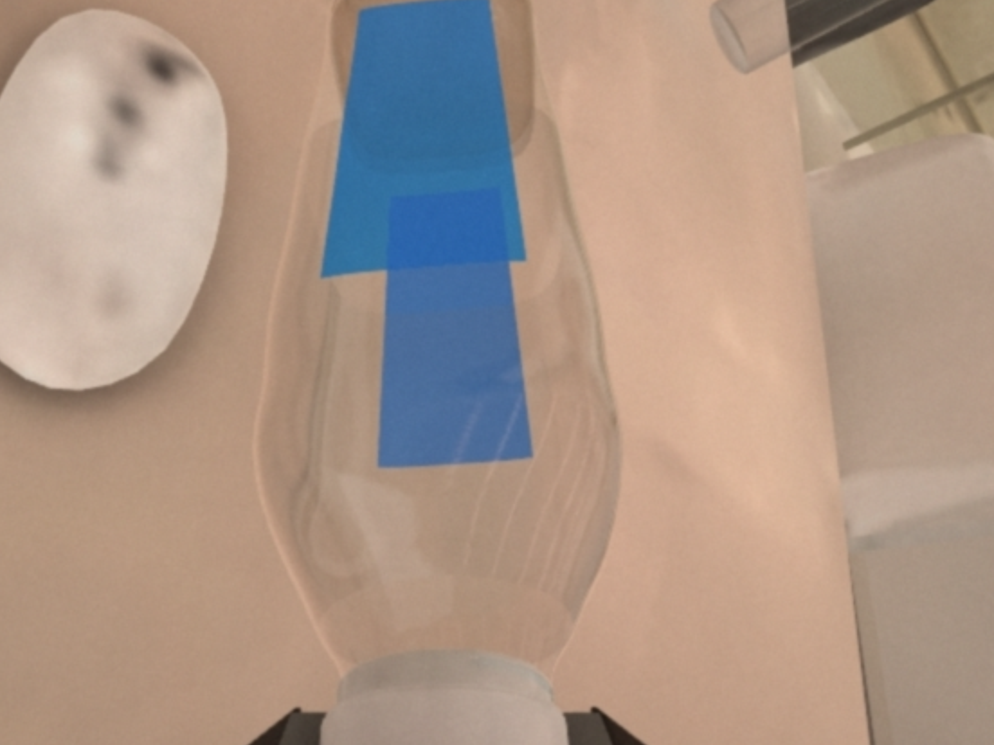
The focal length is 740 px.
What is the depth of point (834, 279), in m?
0.837
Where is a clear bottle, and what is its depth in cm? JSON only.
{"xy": [431, 335], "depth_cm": 10.7}
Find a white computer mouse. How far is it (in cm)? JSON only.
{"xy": [107, 186], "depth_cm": 18.6}
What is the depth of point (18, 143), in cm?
18.1
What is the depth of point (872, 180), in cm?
84.6
